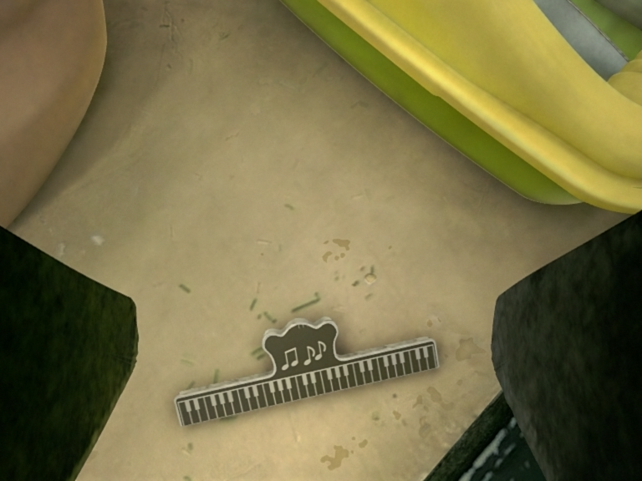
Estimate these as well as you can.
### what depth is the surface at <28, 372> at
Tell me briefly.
Roughly 6.3 cm from the viewpoint.

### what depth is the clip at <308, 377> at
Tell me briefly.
30.0 cm, roughly.

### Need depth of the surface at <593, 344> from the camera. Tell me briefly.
About 6.2 cm from the camera.

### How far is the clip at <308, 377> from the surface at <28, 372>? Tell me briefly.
I get 24.6 cm.

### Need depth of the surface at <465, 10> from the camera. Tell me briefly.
The depth is 23.6 cm.

